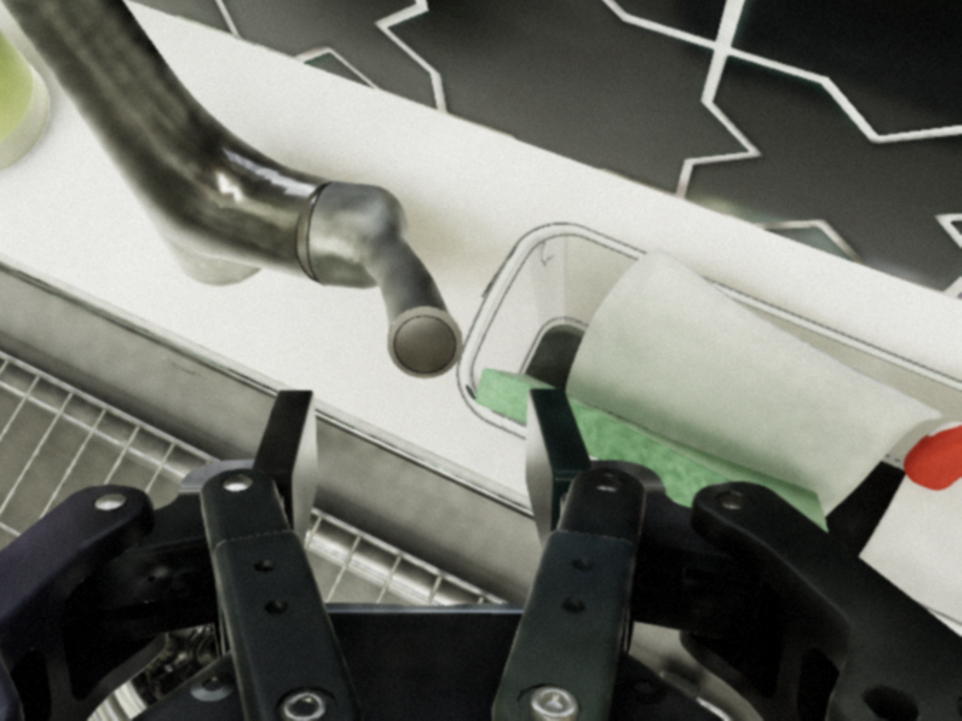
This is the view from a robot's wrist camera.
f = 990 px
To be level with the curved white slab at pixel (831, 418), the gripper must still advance 9.6 centimeters.
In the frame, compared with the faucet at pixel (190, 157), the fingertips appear lower.
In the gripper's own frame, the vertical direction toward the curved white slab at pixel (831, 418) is down.
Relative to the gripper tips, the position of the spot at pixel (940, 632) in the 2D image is lower.
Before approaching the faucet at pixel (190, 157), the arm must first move 7.7 centimeters to the left and 3.0 centimeters up.
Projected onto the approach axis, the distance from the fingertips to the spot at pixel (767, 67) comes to 12.4 centimeters.
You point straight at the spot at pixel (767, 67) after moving 10.6 centimeters to the right and 6.2 centimeters up.
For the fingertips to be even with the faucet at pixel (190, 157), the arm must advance 14.8 centimeters.
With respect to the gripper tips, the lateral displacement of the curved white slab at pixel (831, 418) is 12.9 centimeters to the right.
